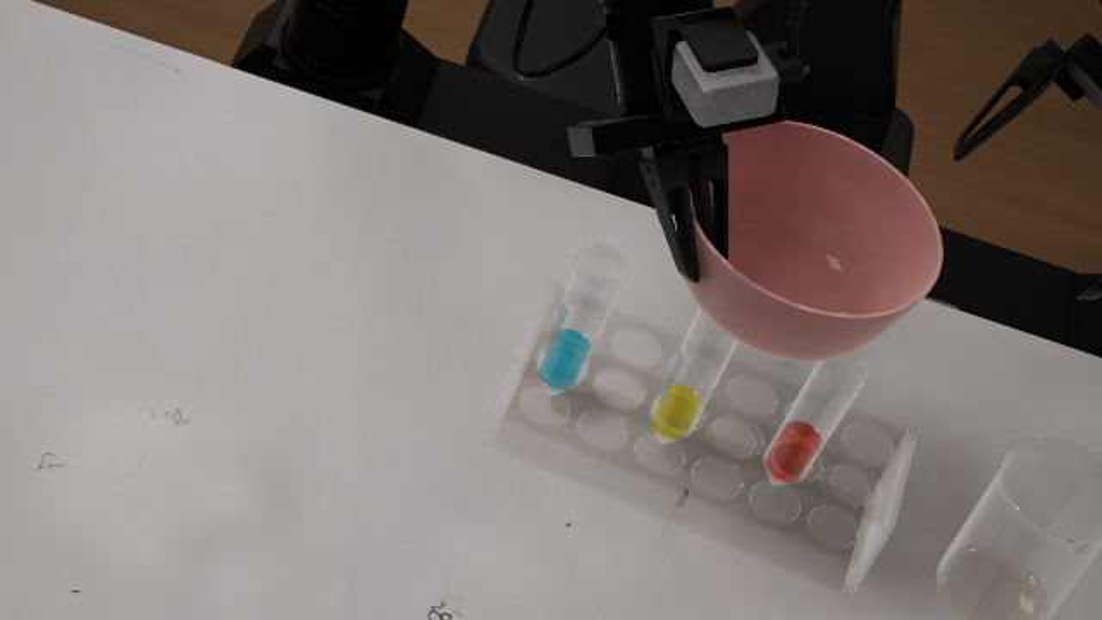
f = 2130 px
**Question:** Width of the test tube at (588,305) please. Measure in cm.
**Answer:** approximately 3 centimetres

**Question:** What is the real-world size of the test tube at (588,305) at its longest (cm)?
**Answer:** approximately 6 centimetres

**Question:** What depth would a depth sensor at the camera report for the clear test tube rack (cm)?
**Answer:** approximately 122 centimetres

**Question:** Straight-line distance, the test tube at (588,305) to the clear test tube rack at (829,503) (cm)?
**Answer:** approximately 18 centimetres

